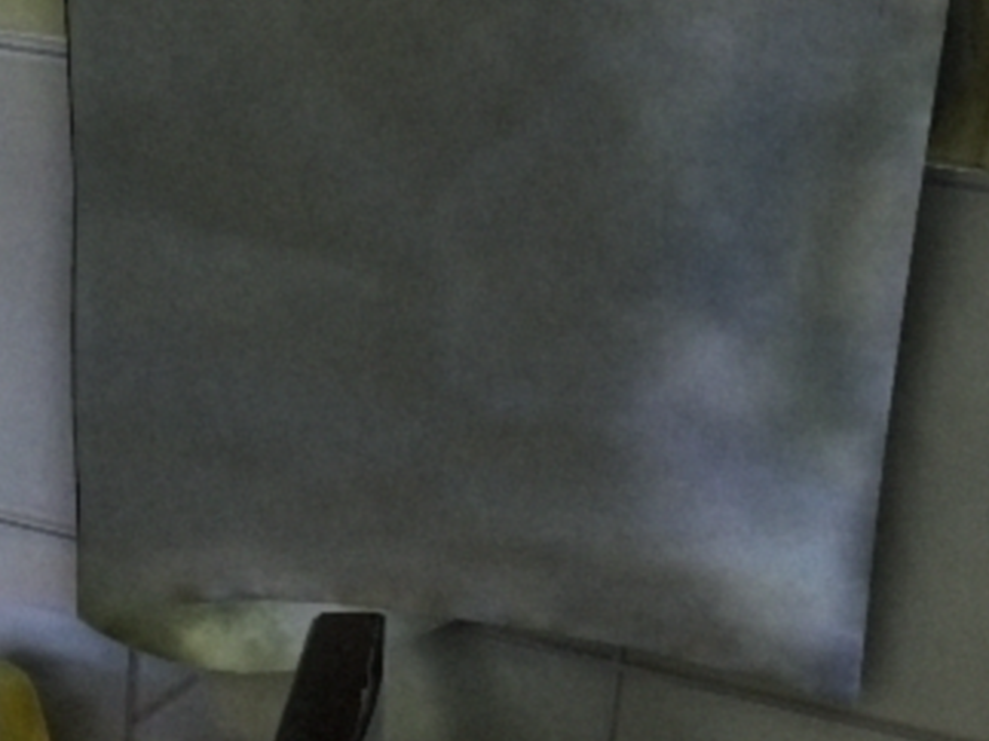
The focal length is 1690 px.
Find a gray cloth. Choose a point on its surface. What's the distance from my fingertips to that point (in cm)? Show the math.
Where the fingertips would meet: pixel (827, 652), depth ≈ 16.7 cm
Gray cloth: pixel (522, 274), depth ≈ 30.7 cm
Ahead = object depth - fingertip depth = 30.7 - 16.7 = 14.0 cm
Right of the fingertips ≈ -2.7 cm
Down from the fingertips ≈ -4.3 cm
Straight-line distance = √(ahead² + right² + down²) = √(14.0² + (-2.7)² + (-4.3)²) = 14.9 cm
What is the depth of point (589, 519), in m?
0.32
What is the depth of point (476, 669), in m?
0.35
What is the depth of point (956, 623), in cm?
31.6
